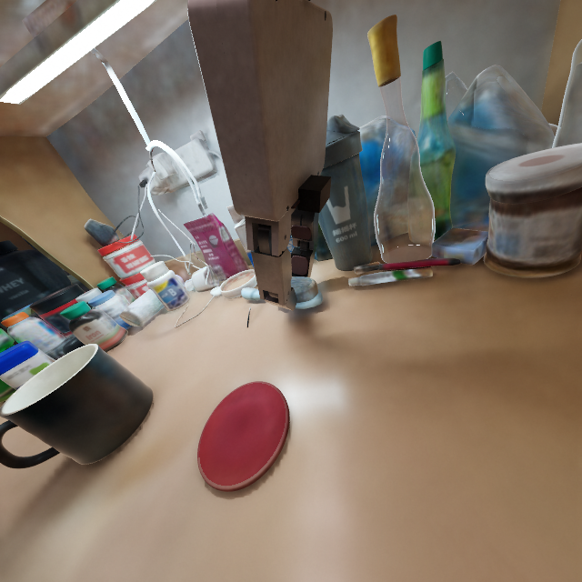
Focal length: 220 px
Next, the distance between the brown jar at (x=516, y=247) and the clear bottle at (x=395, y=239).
13.0 centimeters
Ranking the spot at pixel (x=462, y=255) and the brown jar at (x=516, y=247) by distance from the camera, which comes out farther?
The spot at pixel (x=462, y=255)
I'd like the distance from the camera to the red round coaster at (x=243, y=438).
19.9 centimeters
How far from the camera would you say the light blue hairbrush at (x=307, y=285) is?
32.3 centimeters
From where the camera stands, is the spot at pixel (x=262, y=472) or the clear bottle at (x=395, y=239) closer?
The spot at pixel (x=262, y=472)
